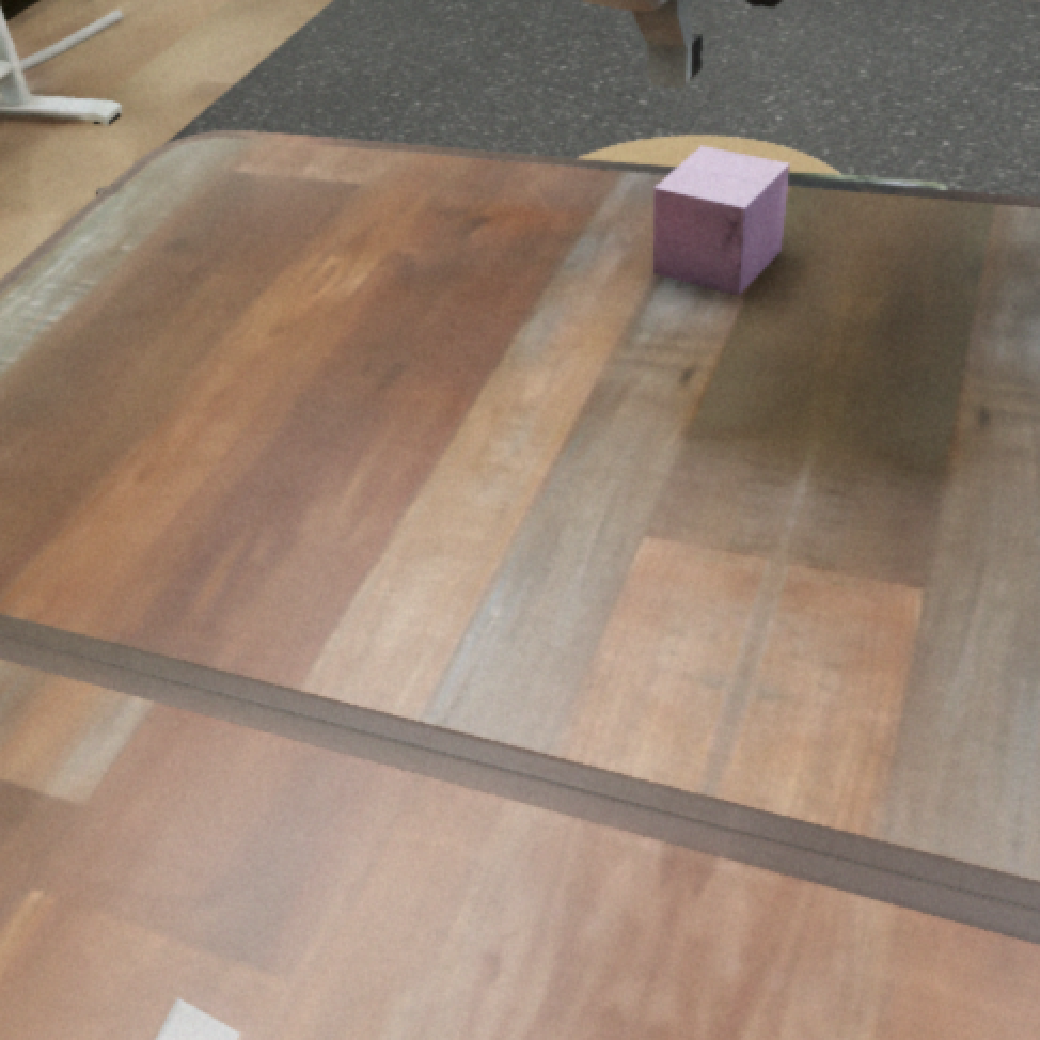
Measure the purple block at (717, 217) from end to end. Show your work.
True span ≈ 6.9 cm
Endpoints: (704, 286), (731, 152)
Span in the image = √((731 − 704)² + (286 − 152)²) = 137 px
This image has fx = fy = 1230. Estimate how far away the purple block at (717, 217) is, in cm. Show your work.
Depth = focal length × true span ÷ span in the image = 1230 × 6.9 ÷ 137 = 61.9 cm
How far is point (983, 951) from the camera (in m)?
0.36
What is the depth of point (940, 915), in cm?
37.3
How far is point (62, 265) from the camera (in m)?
0.72
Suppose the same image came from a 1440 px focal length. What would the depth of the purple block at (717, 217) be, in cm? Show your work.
Depth = focal length × true span ÷ span in the image = 1440 × 6.9 ÷ 137 = 72.5 cm
